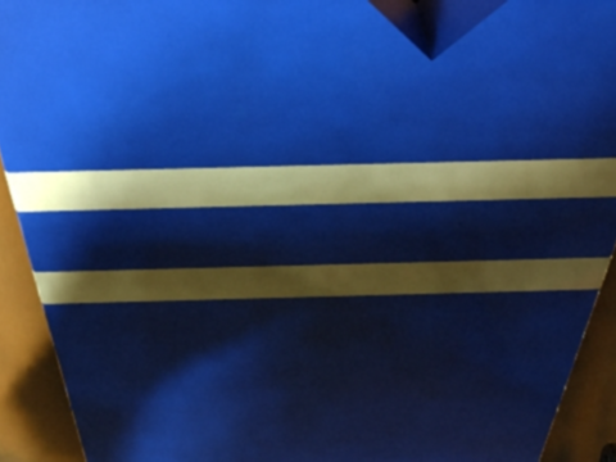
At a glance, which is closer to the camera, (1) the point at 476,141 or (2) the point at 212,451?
(1) the point at 476,141

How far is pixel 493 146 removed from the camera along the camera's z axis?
0.226 feet

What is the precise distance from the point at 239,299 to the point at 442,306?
0.060 feet

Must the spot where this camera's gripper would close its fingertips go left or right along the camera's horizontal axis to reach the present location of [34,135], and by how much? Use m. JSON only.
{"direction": "left", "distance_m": 0.018}

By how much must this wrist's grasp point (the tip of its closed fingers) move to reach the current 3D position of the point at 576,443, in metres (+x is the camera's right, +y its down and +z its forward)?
(0.036, -0.003, 0.015)

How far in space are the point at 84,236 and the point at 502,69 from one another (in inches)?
1.40

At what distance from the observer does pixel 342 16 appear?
60 mm

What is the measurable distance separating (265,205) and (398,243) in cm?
1.2

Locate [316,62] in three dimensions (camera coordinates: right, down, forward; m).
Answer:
(0.001, -0.012, 0.063)

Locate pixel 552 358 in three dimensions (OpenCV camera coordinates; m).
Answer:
(0.024, 0.012, 0.087)

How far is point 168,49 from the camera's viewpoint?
2.42 inches

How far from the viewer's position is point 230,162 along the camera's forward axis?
0.068m

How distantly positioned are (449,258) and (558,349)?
0.018m

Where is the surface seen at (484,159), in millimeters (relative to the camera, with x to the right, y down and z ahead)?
(14, -6, 70)

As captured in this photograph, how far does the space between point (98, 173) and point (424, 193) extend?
26 mm

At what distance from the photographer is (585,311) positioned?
83 millimetres

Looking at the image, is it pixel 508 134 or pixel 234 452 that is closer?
pixel 508 134

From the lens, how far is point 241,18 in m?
0.060

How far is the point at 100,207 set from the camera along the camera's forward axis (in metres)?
0.071

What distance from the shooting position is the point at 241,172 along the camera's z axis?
0.069 meters

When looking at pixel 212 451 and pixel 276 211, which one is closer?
pixel 276 211

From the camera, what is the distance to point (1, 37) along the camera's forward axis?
6.0 cm

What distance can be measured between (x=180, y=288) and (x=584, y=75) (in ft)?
0.122

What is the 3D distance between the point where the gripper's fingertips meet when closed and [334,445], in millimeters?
9
